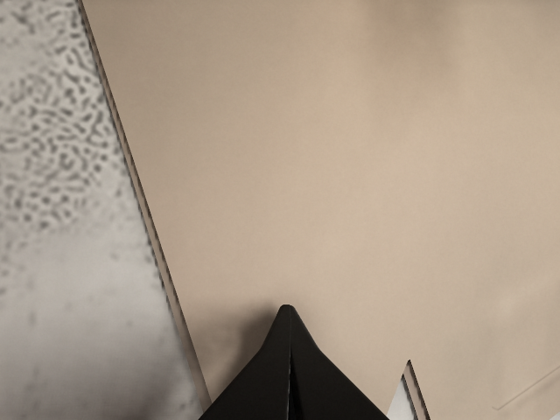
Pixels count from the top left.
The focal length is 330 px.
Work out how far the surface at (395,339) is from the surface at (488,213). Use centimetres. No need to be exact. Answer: About 8 centimeters.
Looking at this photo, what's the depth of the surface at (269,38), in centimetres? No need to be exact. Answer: About 14 centimeters.
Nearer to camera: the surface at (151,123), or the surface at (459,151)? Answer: The surface at (151,123).
